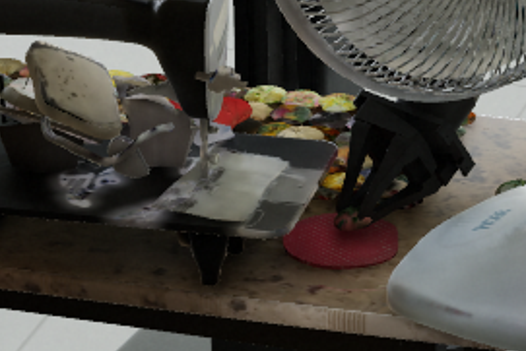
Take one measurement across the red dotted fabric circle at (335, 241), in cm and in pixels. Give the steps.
Real span: about 9.6 cm
Endpoints: (283, 241), (397, 241)
Apparent span = 397 - 283 = 114 px
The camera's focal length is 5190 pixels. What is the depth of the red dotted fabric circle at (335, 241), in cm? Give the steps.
Depth = focal length * real span / apparent span = 5190 * 9.6 / 114 = 437.1 cm
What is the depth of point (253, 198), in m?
4.26
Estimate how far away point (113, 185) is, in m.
4.30
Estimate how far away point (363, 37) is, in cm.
414.1
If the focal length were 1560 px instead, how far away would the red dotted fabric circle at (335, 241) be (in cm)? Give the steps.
Depth = focal length * real span / apparent span = 1560 * 9.6 / 114 = 131.4 cm
